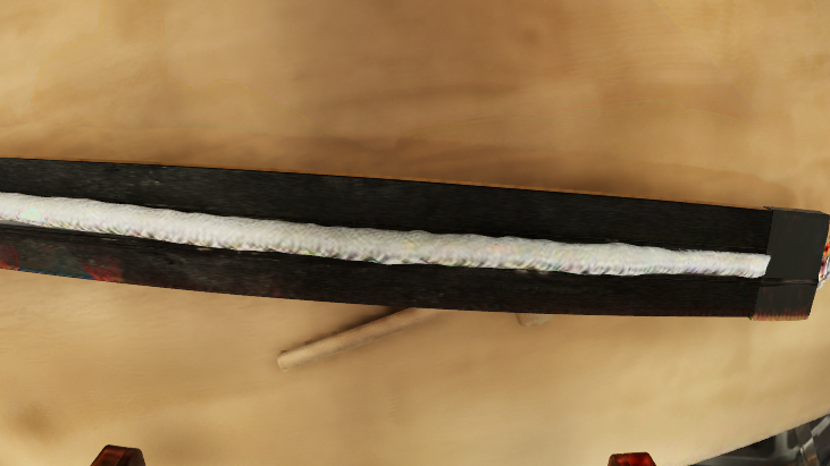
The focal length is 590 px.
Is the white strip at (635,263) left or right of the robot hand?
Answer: Easy: right.
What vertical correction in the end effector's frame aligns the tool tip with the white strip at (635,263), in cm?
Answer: Move the gripper 2.4 cm down.
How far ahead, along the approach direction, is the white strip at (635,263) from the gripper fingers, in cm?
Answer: About 18.9 cm.
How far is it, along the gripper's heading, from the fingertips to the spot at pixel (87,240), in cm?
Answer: 18.9 cm more.
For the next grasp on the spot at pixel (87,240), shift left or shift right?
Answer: Looks like left.
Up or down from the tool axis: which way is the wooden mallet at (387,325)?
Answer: Move the gripper down.
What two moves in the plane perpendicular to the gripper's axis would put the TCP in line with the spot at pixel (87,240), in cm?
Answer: Aligning the claw with the spot at pixel (87,240) in the tool frame takes 16.7 cm to the left and 1.3 cm down.
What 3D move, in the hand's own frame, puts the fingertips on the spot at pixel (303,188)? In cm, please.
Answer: Shift 4.3 cm to the left, 1.4 cm up and 19.5 cm forward.
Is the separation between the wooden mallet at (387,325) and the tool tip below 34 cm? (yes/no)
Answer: yes
